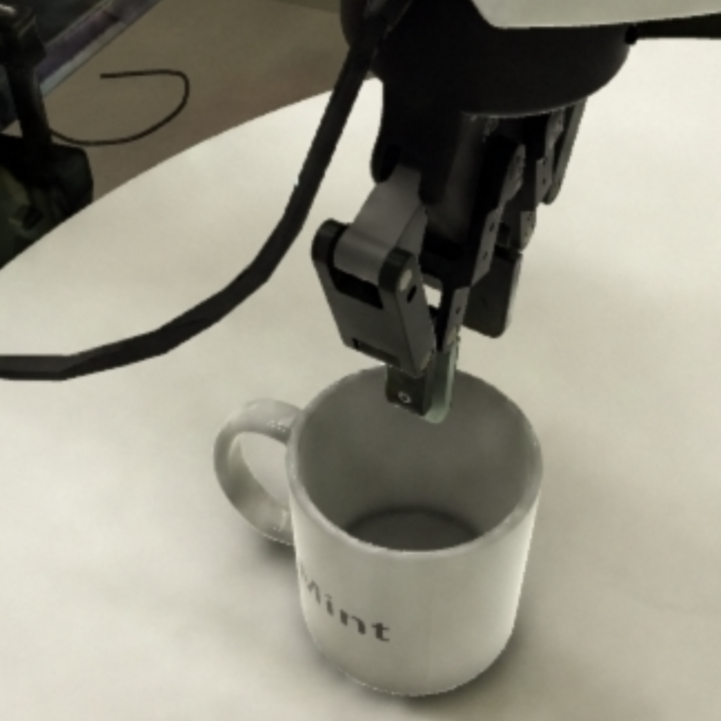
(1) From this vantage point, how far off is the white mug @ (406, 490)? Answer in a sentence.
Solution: From the viewpoint of this photo, the white mug @ (406, 490) is 45.2 centimetres away.
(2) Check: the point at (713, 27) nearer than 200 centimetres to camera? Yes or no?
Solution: Yes
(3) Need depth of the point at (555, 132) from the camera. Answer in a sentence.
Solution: The z-distance from the camera to the point at (555, 132) is 32.4 centimetres.
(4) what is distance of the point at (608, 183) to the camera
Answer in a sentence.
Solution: The camera's distance to the point at (608, 183) comes out to 61.7 centimetres.
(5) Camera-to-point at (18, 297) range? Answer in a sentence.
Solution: The scene depth at the point at (18, 297) is 55.8 centimetres.
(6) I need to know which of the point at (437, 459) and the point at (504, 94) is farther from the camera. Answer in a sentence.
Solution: As for the point at (437, 459) and the point at (504, 94), the farther away is the point at (437, 459).
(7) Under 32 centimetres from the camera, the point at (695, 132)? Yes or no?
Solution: No
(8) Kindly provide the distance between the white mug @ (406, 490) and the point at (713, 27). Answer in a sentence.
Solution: The point at (713, 27) lies at a distance from the white mug @ (406, 490) of about 88.0 centimetres.
